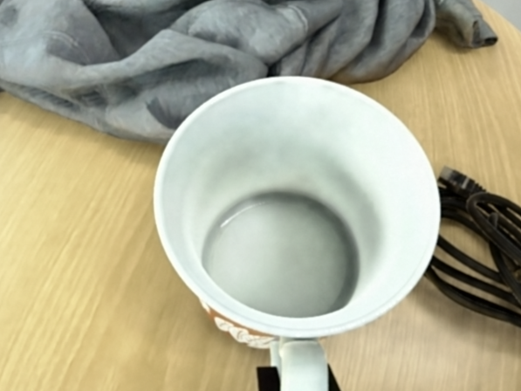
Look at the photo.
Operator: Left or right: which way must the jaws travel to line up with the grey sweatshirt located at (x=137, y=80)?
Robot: Left
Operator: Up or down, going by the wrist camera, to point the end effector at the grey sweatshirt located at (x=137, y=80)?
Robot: Up
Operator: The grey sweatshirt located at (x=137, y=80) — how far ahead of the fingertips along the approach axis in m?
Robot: 0.077 metres
